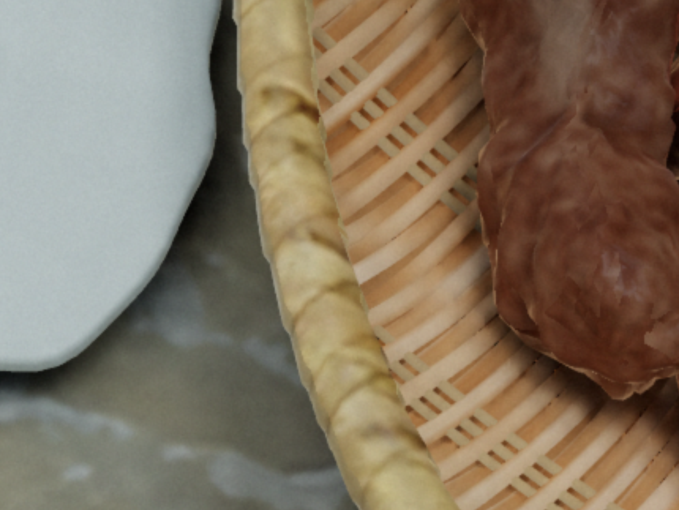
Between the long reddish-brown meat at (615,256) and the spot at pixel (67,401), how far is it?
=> Roughly 7.4 cm in a straight line.
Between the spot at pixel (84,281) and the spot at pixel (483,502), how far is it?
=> Roughly 7.1 cm in a straight line.
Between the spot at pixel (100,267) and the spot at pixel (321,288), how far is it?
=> Roughly 5.1 cm in a straight line.
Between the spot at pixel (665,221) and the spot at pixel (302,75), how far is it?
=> Roughly 4.3 cm in a straight line.
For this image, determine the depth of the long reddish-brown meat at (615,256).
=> Its depth is about 33.0 cm.
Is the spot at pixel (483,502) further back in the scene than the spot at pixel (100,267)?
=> no
